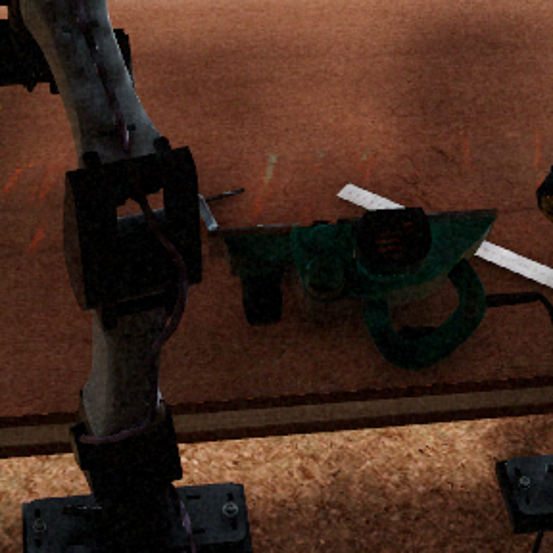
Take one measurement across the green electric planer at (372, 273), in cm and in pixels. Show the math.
Physical size ≈ 15.5 cm
Endpoints: (365, 213), (383, 357)
Size in pixels = √((383 − 365)² + (357 − 213)²) = 145 px
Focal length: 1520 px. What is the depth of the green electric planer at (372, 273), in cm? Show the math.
Distance from the camera = focal length × physical size ÷ size in pixels = 1520 × 15.5 ÷ 145 = 162.5 cm
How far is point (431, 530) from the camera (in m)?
2.329
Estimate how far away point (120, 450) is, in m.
1.315
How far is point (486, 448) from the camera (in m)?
2.456
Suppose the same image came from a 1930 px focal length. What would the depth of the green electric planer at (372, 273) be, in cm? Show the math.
Distance from the camera = focal length × physical size ÷ size in pixels = 1930 × 15.5 ÷ 145 = 206.3 cm
